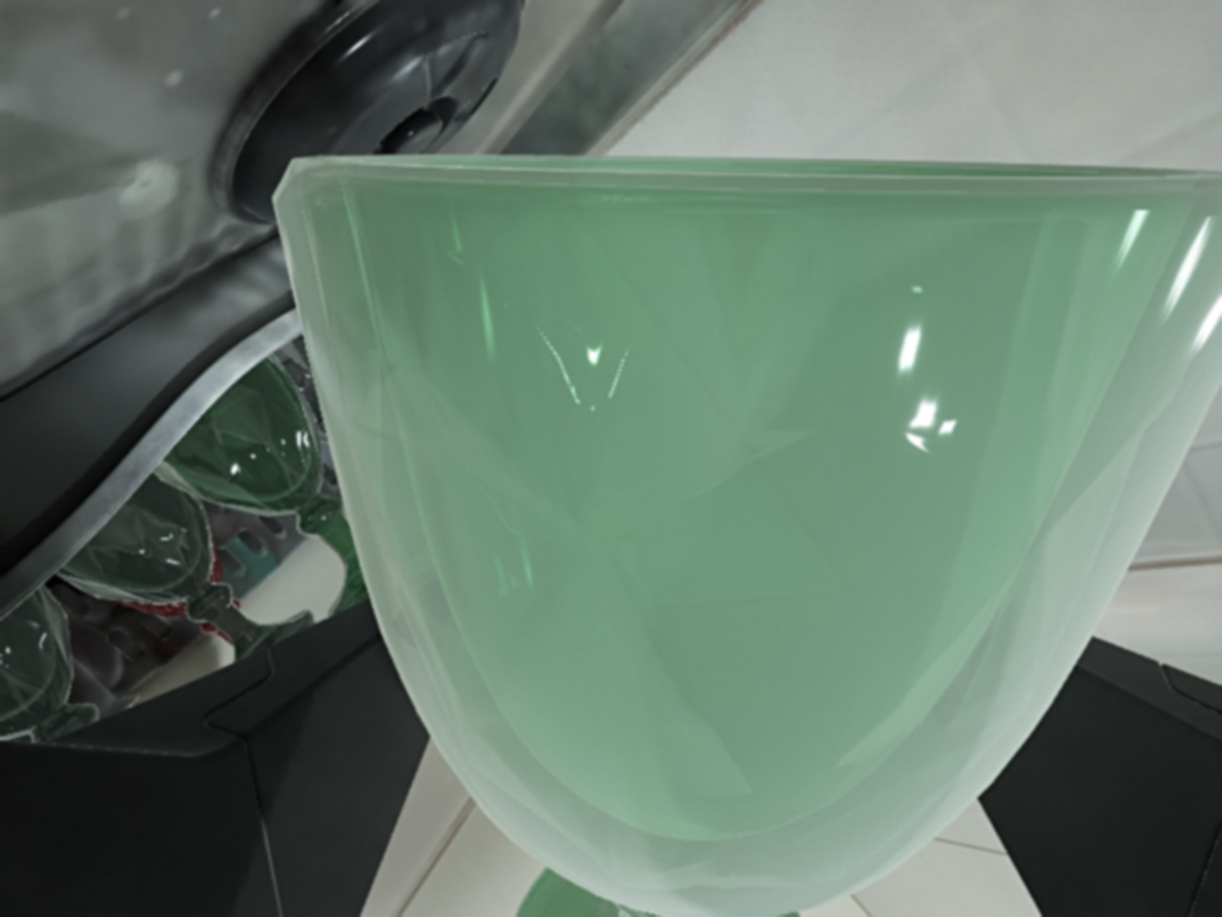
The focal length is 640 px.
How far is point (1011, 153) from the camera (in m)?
0.270
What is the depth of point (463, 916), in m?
0.567
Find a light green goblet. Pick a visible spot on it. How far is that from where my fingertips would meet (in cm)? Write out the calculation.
Where the fingertips would meet: at (666, 602), depth ≈ 10.4 cm
Light green goblet: at (716, 564), depth ≈ 3.6 cm
Ahead = object depth - fingertip depth = 3.6 - 10.4 = -6.8 cm
Right of the fingertips ≈ -0.3 cm
Down from the fingertips ≈ -1.7 cm
Distance = √(ahead² + right² + down²) = √((-6.8)² + (-0.3)² + (-1.7)²) = 7.0 cm
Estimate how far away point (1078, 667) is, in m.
0.067
